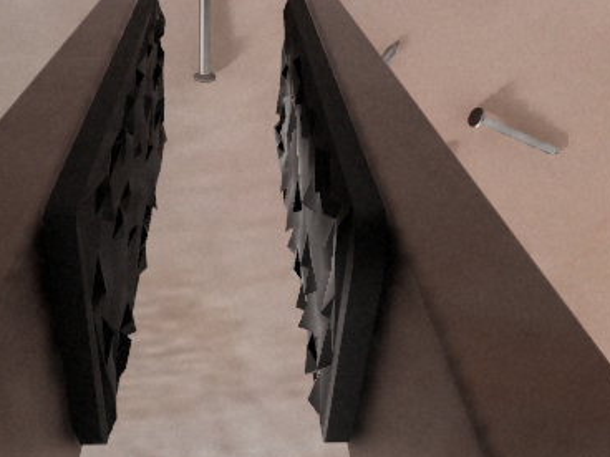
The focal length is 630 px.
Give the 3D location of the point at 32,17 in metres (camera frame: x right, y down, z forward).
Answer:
(-0.052, -0.040, 0.114)

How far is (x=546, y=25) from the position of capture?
0.420 ft

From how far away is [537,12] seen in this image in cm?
12.6

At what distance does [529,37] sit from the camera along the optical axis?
0.423ft

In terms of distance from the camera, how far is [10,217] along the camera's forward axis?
3.5 centimetres

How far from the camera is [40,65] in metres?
0.12

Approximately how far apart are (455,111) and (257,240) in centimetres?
5.3

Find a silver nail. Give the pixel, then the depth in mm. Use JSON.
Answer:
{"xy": [203, 12], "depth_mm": 115}

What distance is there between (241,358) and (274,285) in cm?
2.6

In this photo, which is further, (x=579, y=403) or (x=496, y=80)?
(x=496, y=80)

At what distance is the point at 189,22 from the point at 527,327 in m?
0.10

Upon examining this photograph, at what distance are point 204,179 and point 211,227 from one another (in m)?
0.01

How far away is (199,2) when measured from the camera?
11.5cm

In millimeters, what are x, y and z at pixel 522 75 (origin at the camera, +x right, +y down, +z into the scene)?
(45, -32, 134)

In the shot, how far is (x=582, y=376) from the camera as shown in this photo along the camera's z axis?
0.095ft

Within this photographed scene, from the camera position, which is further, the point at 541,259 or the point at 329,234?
the point at 541,259

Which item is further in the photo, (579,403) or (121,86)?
(121,86)

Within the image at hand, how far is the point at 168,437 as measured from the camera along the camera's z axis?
0.19 m
